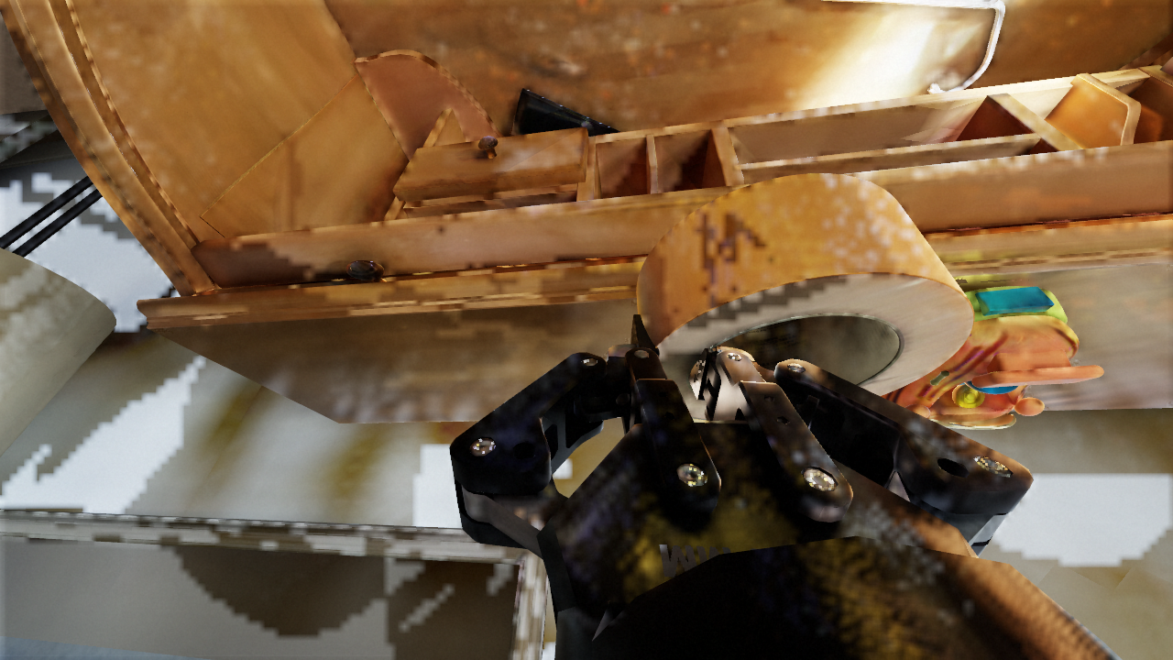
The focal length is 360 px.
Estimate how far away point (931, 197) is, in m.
0.231
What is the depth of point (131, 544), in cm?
44.6
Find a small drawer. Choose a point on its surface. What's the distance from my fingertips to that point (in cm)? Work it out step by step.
Where the fingertips would meet: at (664, 334), depth ≈ 17.2 cm
Small drawer: at (435, 173), depth ≈ 39.8 cm
Forward = object depth − fingertip depth = 39.8 − 17.2 = 22.6 cm
Right of the fingertips ≈ -20.2 cm
Down from the fingertips ≈ -17.4 cm
Distance = √(forward² + right² + down²) = √(22.6² + (-20.2)² + (-17.4)²) = 35.0 cm
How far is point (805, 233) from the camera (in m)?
0.114
